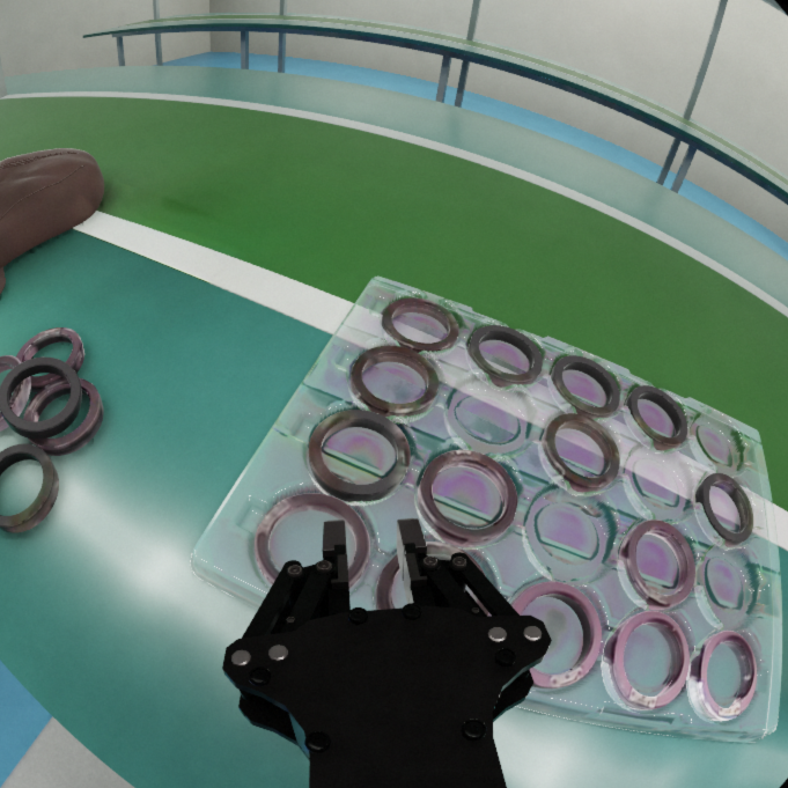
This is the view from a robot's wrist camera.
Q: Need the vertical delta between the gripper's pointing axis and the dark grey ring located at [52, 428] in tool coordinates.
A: 11 mm up
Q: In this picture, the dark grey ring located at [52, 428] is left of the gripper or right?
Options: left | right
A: left
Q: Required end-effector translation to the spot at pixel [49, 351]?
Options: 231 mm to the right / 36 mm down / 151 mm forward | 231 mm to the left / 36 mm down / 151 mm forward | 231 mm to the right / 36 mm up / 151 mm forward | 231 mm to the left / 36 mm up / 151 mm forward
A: 231 mm to the left / 36 mm up / 151 mm forward
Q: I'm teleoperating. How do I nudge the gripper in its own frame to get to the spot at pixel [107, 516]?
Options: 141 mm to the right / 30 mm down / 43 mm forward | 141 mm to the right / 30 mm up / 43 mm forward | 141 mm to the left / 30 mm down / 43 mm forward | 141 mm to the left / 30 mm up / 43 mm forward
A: 141 mm to the left / 30 mm down / 43 mm forward
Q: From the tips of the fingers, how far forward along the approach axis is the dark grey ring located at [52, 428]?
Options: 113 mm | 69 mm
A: 69 mm
